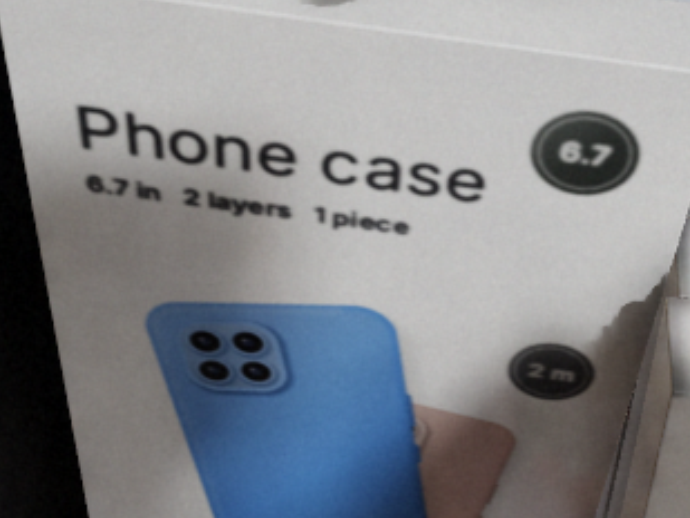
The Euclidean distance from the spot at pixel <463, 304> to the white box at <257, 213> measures 3.1 centimeters.
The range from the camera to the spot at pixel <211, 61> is 15.5 centimeters.
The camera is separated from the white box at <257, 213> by 17.2 centimeters.
